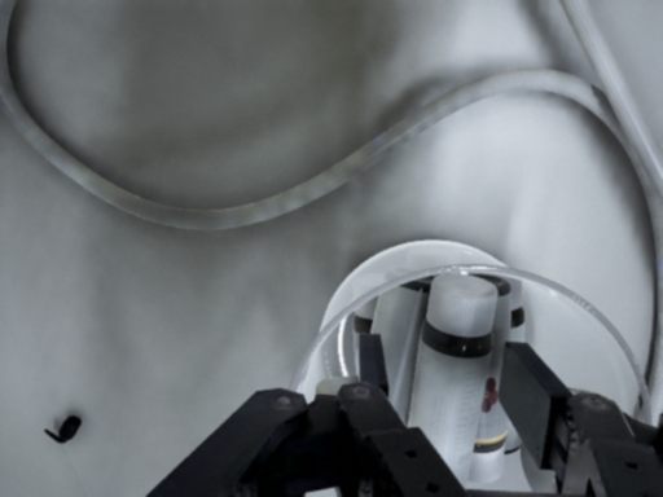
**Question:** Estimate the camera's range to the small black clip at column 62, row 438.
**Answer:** Looks like 238mm.

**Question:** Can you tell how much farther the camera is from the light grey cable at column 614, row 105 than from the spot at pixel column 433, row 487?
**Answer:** 93mm more distance.

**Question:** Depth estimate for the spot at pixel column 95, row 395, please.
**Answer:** 240mm or so.

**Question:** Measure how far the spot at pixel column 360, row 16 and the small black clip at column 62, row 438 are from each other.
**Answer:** Around 237mm.

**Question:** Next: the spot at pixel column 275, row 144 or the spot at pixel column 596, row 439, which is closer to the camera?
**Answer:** That's the spot at pixel column 596, row 439.

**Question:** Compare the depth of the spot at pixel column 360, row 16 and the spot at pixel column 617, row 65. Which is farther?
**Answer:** The spot at pixel column 360, row 16, it's more distant.

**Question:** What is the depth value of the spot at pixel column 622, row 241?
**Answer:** Roughly 211mm.

